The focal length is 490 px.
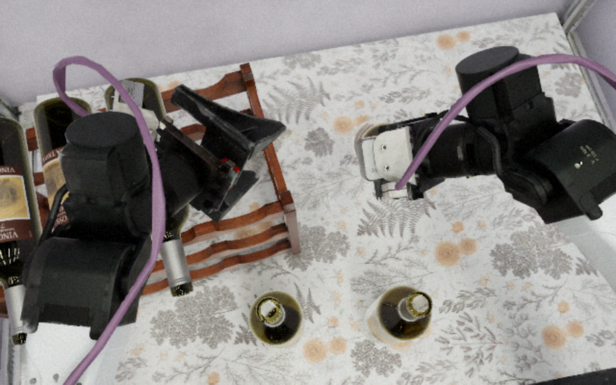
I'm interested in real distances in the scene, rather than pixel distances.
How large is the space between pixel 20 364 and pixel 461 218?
829 mm

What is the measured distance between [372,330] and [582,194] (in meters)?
0.438

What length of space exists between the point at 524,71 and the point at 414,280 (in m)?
0.519

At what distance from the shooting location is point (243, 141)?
47.2cm

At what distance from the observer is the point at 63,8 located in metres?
0.810

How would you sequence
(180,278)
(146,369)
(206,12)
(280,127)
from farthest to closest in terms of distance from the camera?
(206,12)
(146,369)
(180,278)
(280,127)

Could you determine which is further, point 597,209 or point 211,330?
point 211,330

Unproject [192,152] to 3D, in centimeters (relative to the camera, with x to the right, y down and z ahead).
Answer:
(-11.4, -3.9, 48.4)

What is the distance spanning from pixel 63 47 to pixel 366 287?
27.65 inches

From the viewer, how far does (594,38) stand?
3.446ft

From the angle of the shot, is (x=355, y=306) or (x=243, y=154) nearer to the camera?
(x=243, y=154)

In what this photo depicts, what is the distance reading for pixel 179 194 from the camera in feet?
1.540

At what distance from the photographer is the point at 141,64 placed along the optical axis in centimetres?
98.7

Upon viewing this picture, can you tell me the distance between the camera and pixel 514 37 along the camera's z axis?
1033mm

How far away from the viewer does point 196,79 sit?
3.311 feet

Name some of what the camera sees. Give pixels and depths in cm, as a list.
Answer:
- brown wooden wine rack (282, 231): 74.4 cm
- green wine bottle (284, 330): 64.2 cm

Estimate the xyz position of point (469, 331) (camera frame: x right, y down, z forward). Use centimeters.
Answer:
(27.7, 23.9, 84.1)

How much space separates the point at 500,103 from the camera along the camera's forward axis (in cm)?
43.7
